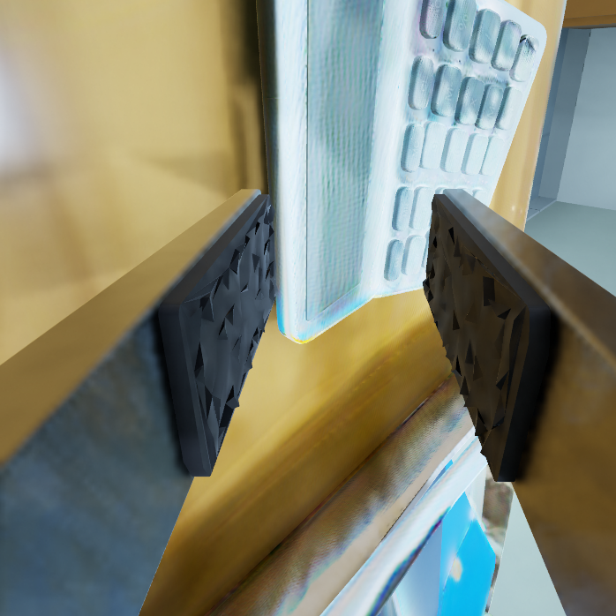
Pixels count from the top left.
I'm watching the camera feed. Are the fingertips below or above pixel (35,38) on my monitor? below
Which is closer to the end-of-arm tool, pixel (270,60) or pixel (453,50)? pixel (270,60)
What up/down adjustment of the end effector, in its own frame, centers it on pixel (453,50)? 42 mm up
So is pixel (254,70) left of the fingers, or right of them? left
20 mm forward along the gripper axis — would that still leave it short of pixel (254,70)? yes
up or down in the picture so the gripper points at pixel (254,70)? up
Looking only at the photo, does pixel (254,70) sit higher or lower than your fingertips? higher
